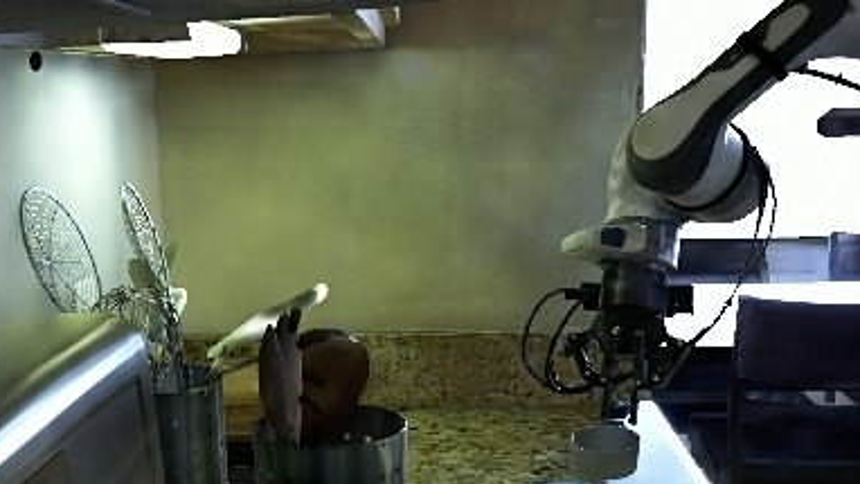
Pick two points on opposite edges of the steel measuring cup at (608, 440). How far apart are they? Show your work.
Actual size ≈ 7.2 cm
Edge pixels: (572, 440), (641, 440)
Size in the image = 641 - 572 = 69 px
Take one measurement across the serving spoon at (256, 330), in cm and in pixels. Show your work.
Actual size ≈ 12.5 cm
Edge pixels: (211, 364), (321, 283)
Size in the image = √((321 - 211)² + (364 - 283)²) = 137 px
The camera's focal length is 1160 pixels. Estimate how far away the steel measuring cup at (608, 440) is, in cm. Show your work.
Distance from the camera = focal length · actual size / size in the image = 1160 · 7.2 / 69 = 121.0 cm
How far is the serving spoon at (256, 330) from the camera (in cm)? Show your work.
Distance from the camera = focal length · actual size / size in the image = 1160 · 12.5 / 137 = 105.8 cm
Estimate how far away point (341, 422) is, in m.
0.948
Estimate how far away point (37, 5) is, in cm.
58.2
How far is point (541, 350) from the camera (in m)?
1.551
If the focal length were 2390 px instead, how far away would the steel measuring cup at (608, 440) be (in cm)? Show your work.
Distance from the camera = focal length · actual size / size in the image = 2390 · 7.2 / 69 = 249.4 cm
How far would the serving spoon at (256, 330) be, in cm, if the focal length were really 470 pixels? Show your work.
Distance from the camera = focal length · actual size / size in the image = 470 · 12.5 / 137 = 42.9 cm
